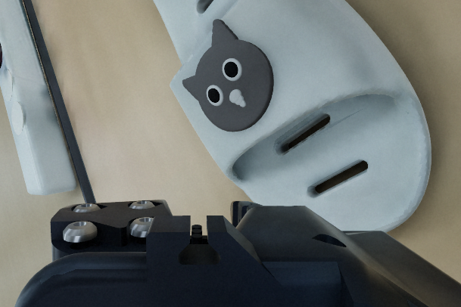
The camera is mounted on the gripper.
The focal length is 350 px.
How far above or below the gripper's pointing line does the power strip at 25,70 sit in the in-hand camera? A rough figure will do.
Answer:
up by 3 inches
Tell me the distance from the viewpoint to the power strip. A rough figure will do.
Answer:
about 17 inches
Tell me the end-effector-frame translation to the point at 70,74. A rough figure will do.
Answer:
left by 5 inches / up by 3 inches / forward by 11 inches
Compute the distance between the fingertips and the point at 276,201. A rough figure will do.
Answer:
about 3 inches
What distance is the point at 235,133 from the camera at? A rough figure will do.
Answer:
about 7 inches
What side-to-side motion aligns the claw with the power strip? A rough figure will do.
Answer:
left by 8 inches
The point at 235,133: lateral and vertical shift needed to align the TCP? A rough figure will do.
Answer:
right by 1 inch / up by 1 inch
